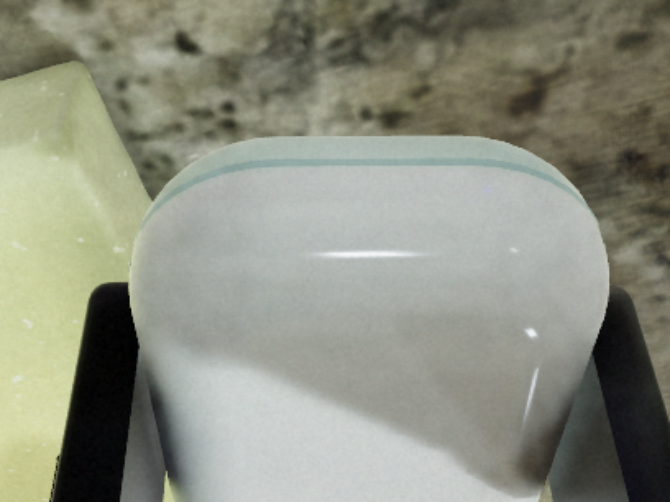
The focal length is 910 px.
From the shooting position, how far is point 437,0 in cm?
13.5

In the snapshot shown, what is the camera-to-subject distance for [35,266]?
0.460 ft

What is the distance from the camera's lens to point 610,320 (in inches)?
3.68

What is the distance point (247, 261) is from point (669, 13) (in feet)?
0.307

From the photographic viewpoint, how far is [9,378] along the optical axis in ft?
0.519

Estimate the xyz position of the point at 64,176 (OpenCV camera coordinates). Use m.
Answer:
(-0.039, -0.011, 0.129)

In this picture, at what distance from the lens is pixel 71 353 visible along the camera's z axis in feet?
0.506

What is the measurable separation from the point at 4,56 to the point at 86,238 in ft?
0.102

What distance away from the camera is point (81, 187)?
0.131 meters

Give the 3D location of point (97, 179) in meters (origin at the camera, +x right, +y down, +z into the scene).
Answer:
(-0.035, -0.011, 0.135)

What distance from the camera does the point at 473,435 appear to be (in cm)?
8.8

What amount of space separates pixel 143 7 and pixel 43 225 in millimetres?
36

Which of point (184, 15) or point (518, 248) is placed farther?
point (184, 15)

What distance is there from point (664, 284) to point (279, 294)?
0.124 m

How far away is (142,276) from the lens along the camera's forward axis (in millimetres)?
79

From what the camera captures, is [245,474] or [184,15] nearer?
[245,474]
